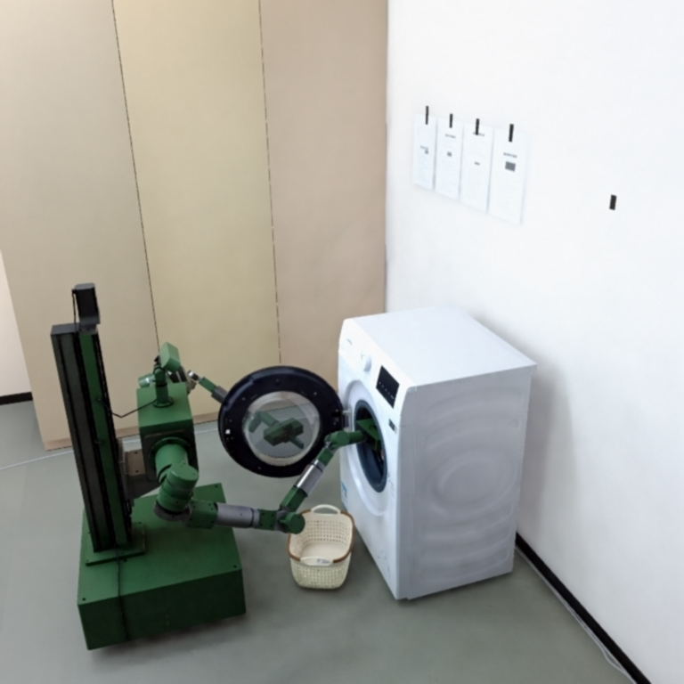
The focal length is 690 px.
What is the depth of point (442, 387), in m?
2.10
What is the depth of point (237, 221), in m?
3.24
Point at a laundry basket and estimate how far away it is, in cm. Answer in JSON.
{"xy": [323, 568], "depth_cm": 240.6}
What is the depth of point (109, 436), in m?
2.13
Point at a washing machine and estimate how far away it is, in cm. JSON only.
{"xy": [426, 494], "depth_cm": 224.0}
